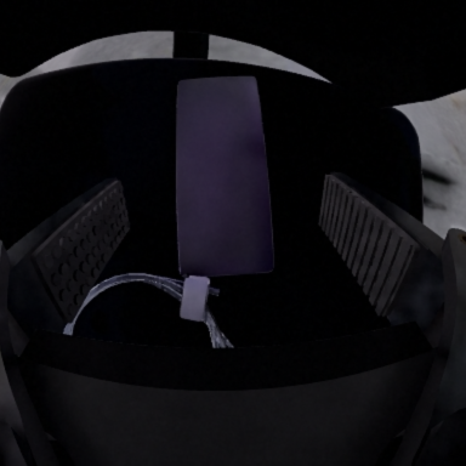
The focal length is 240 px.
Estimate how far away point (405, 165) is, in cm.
17.0
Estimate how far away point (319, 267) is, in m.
0.17
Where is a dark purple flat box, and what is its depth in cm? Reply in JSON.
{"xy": [222, 164], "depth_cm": 15.6}
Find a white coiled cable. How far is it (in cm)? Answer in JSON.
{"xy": [192, 294], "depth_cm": 14.7}
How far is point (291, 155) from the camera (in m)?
0.17
